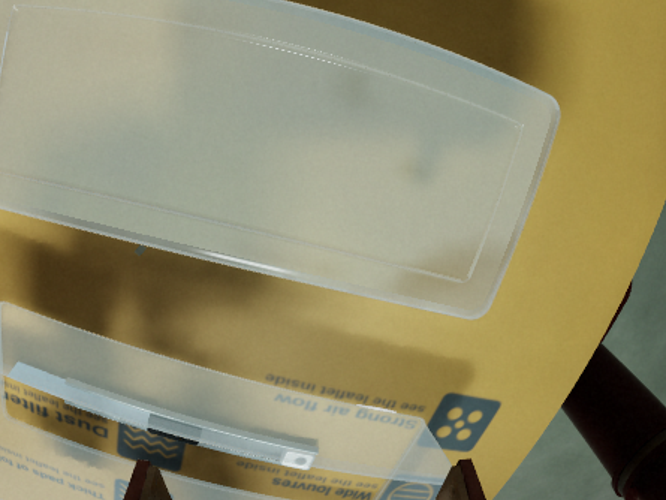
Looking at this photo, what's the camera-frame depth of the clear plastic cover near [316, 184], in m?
0.197 m
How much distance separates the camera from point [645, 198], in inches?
8.7 in
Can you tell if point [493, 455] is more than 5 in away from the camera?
Yes
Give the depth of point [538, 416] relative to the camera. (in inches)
10.5 in
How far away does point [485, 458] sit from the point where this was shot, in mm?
276 mm
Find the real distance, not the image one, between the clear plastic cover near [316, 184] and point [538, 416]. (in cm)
21.6 cm
